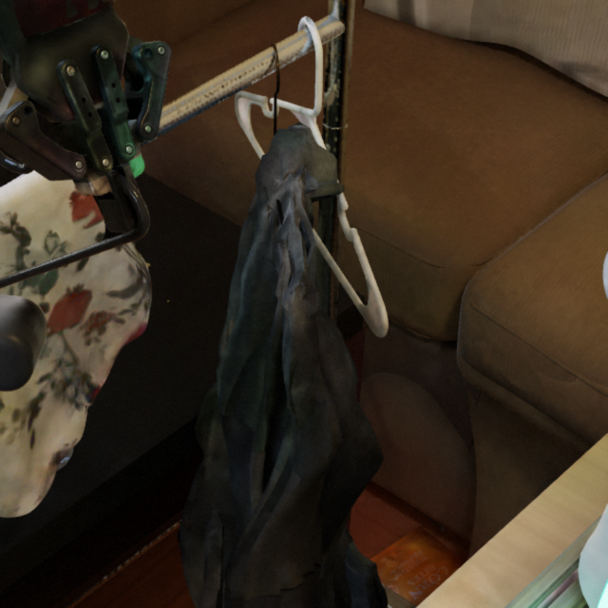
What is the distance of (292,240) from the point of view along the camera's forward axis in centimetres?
158.8

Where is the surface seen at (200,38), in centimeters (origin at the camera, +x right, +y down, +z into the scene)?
(-14.2, -36.5, 251.8)

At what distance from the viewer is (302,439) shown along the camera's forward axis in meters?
1.607

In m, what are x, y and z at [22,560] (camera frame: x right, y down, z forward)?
(-0.275, 0.250, 1.789)

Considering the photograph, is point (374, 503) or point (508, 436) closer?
point (508, 436)

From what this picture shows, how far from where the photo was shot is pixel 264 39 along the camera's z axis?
2.514 m

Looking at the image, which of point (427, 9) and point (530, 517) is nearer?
point (530, 517)

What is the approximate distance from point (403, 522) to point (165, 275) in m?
0.550

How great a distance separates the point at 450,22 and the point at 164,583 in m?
0.850

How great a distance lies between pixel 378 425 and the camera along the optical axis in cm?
237.4

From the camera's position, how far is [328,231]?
1.906 metres

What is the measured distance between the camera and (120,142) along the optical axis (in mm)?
1053

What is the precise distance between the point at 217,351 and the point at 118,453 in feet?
0.619

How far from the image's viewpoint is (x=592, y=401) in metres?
2.012

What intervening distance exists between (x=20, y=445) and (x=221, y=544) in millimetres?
324

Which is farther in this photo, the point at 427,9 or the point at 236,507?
the point at 427,9

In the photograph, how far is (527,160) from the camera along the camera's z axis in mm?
2272

